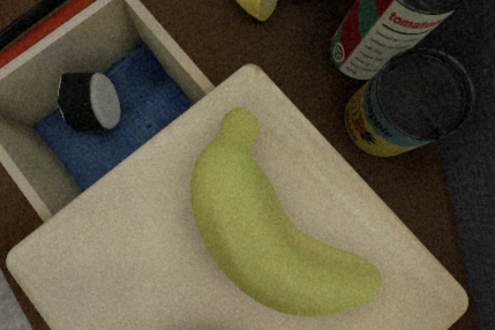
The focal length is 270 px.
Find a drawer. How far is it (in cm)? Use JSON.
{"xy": [102, 39], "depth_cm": 16.6}
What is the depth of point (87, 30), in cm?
15.4
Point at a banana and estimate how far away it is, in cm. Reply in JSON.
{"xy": [248, 256], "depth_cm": 8.8}
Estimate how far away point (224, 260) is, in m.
0.091
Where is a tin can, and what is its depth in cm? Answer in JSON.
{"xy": [417, 117], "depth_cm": 18.1}
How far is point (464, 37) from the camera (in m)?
0.201
